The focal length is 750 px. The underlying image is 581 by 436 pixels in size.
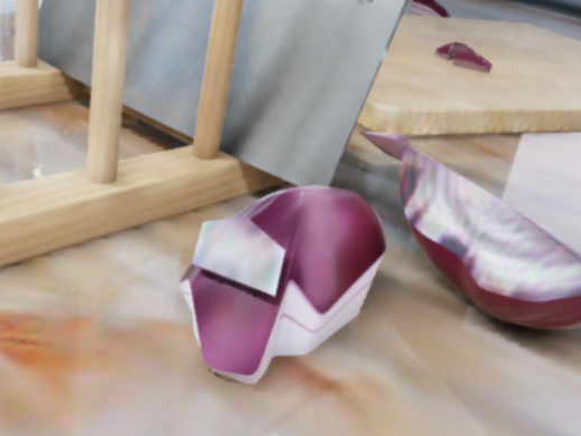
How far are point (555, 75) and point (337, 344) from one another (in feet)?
1.18

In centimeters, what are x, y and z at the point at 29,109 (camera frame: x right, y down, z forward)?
(-11.2, -4.7, 32.2)

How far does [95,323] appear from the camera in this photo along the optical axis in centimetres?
19.1

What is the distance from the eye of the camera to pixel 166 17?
0.955 feet

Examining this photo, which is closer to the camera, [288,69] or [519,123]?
[288,69]

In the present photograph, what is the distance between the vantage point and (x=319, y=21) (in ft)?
0.82

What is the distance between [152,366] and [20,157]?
0.426 ft

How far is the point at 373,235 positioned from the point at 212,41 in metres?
0.09

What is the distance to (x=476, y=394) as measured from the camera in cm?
19.1

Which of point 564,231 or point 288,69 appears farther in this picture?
point 564,231

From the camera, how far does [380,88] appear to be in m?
0.39

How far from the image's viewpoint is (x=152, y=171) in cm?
24.5

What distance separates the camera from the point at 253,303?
0.589 feet

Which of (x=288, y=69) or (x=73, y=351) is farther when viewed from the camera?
(x=288, y=69)

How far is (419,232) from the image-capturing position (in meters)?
0.23

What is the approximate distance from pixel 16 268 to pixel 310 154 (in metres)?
0.10

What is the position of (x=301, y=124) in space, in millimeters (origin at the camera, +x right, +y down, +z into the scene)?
(4, -31, 250)
